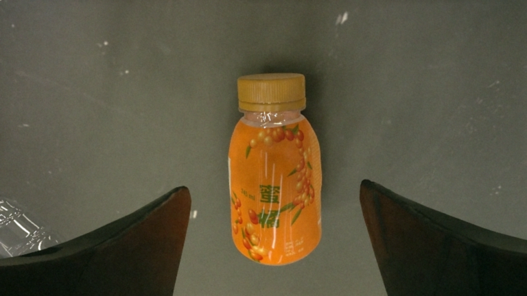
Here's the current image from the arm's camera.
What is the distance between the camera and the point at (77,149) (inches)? I'd say 9 in.
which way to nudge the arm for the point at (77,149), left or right Left, that's it.
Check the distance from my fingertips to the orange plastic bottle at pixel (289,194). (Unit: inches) That's about 1 in.
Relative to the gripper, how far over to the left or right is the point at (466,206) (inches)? 6 in right to line up with the point at (466,206).
